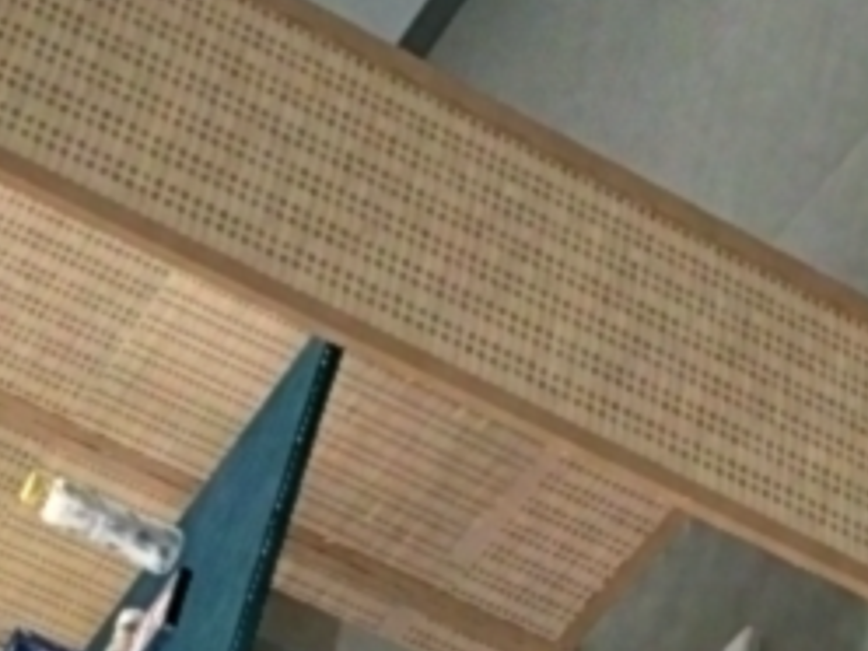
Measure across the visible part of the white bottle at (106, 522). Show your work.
Real span: about 19.0 cm
Edge pixels: (42, 493), (177, 555)
Span in the image = sqrt((177 - 42)^2 + (555 - 493)^2) = 149 px
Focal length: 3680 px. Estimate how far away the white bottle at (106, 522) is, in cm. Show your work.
Depth = focal length * real span / span in the image = 3680 * 19.0 / 149 = 469.3 cm
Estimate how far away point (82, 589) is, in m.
5.655
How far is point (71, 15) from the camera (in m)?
3.918
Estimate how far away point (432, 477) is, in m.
5.384
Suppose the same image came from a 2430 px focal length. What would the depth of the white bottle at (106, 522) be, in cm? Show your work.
Depth = focal length * real span / span in the image = 2430 * 19.0 / 149 = 309.9 cm
